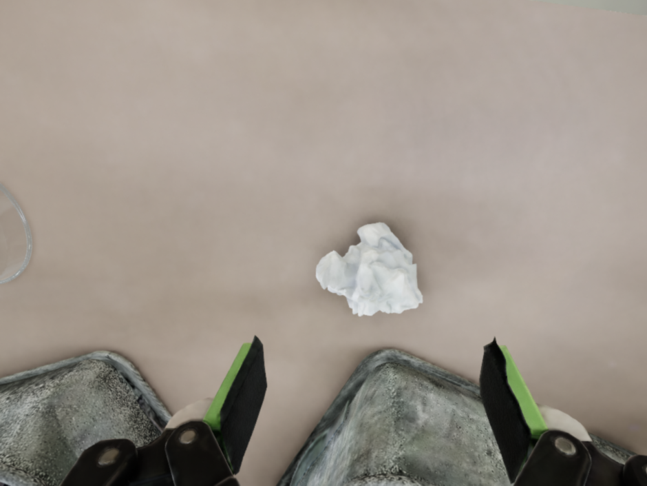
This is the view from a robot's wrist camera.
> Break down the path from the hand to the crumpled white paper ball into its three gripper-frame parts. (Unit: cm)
Left 0.5 cm, up 0.6 cm and forward 4.5 cm.
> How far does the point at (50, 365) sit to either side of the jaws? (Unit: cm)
Left 24.8 cm.
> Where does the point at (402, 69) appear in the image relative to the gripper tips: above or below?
Above.
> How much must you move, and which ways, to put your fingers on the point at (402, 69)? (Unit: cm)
Right 1.4 cm, up 11.2 cm and forward 8.6 cm.
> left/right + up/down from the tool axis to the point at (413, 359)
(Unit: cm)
Right 3.0 cm and down 7.7 cm.
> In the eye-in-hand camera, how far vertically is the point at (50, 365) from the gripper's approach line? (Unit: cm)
Down 9.8 cm.
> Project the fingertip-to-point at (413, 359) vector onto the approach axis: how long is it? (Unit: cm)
8.2 cm.
